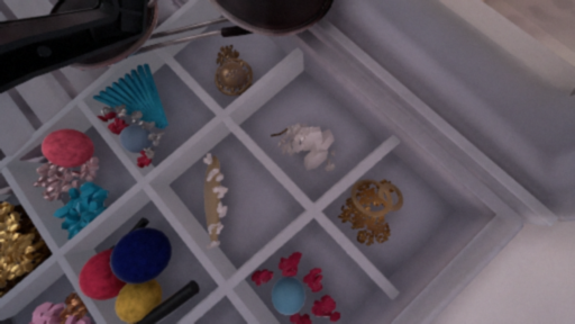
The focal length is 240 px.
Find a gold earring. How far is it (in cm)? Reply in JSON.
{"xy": [233, 81], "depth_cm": 11.4}
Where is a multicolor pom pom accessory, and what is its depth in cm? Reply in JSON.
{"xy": [97, 278], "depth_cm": 9.5}
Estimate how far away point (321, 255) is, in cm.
10.6
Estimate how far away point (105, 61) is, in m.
0.09
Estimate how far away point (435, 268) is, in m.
0.08
